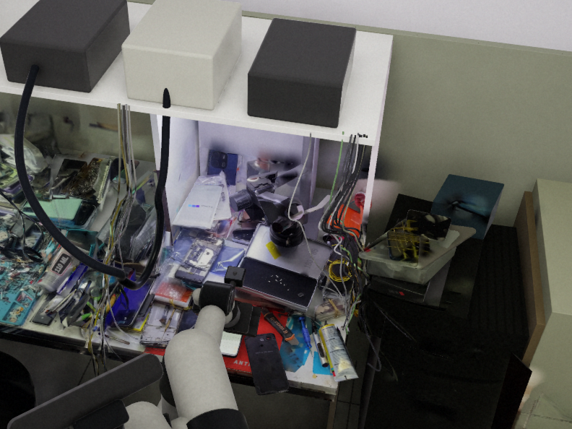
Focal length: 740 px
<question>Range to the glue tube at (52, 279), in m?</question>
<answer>1.80 m</answer>
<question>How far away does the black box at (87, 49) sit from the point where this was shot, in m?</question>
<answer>1.50 m</answer>
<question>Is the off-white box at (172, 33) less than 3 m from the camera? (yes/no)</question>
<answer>Yes</answer>
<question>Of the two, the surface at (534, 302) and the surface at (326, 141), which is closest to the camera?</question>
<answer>The surface at (534, 302)</answer>
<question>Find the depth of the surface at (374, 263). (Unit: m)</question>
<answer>1.68 m</answer>
